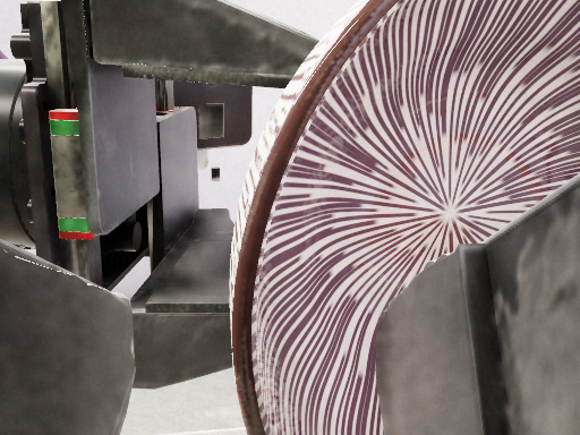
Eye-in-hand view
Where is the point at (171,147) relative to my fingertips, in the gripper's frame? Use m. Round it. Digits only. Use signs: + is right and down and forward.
-0.03, 0.03, 0.12

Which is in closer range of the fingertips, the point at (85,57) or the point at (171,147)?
point at (85,57)

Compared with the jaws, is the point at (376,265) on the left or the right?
right

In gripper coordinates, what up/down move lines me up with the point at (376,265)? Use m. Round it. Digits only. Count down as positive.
0.02

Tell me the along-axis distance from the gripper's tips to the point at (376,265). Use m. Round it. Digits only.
0.04

